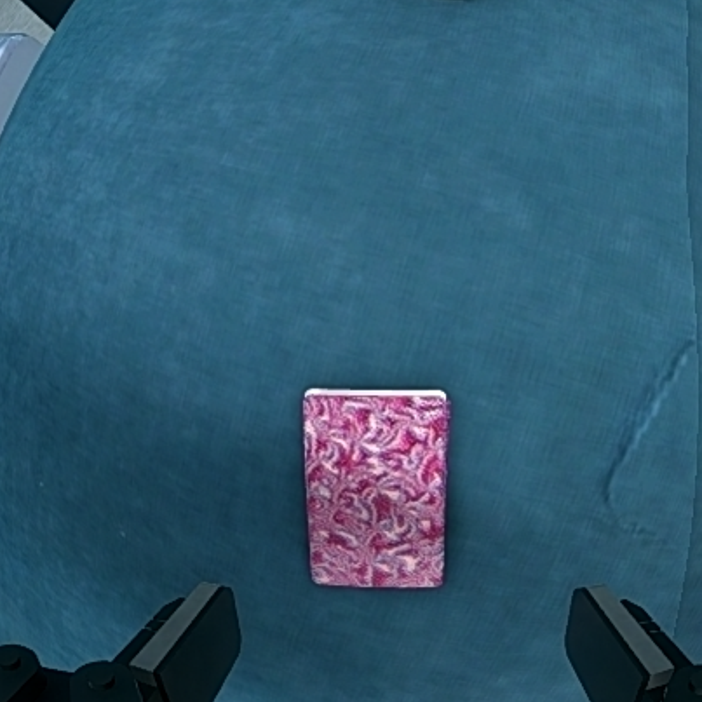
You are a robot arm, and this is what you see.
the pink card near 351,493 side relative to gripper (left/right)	left
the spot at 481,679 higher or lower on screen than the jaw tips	lower
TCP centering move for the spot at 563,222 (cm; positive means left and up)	(-6.9, 11.9)
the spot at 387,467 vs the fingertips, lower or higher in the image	higher
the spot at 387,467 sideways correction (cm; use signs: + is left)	0.7
